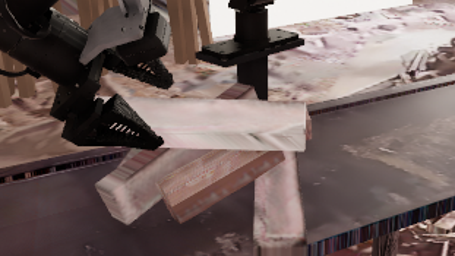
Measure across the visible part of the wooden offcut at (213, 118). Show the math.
Real span ≈ 5.3 cm
Opposite edges: (213, 149), (214, 99)
Span in the image = √((214 − 213)² + (149 − 99)²) = 50 px
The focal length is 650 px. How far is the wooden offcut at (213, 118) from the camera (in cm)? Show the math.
Distance = focal length × real span ÷ span in the image = 650 × 5.3 ÷ 50 = 68.9 cm
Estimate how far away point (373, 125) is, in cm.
90.9
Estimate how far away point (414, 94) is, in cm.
102.6
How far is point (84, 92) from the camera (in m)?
0.573
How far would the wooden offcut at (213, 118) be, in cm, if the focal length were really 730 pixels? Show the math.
Distance = focal length × real span ÷ span in the image = 730 × 5.3 ÷ 50 = 77.4 cm
